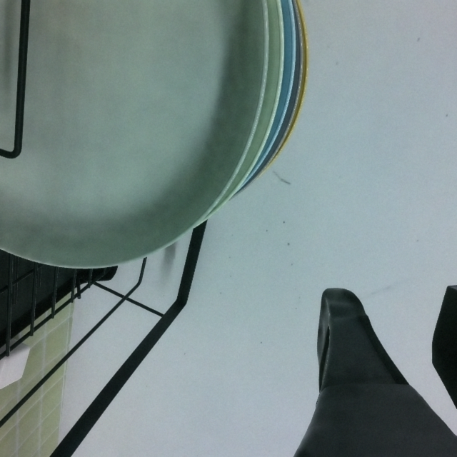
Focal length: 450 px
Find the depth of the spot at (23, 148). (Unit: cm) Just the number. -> 20.7
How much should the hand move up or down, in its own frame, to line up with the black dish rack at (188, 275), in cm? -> 15.7 down
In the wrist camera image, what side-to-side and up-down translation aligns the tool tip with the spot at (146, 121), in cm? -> 7.5 left, 3.7 up
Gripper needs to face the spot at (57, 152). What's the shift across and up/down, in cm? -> 11.8 left, 2.2 up
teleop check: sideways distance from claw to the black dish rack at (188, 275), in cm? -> 8.1 left
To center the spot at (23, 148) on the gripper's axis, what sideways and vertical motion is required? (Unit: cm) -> 13.5 left, 2.3 up
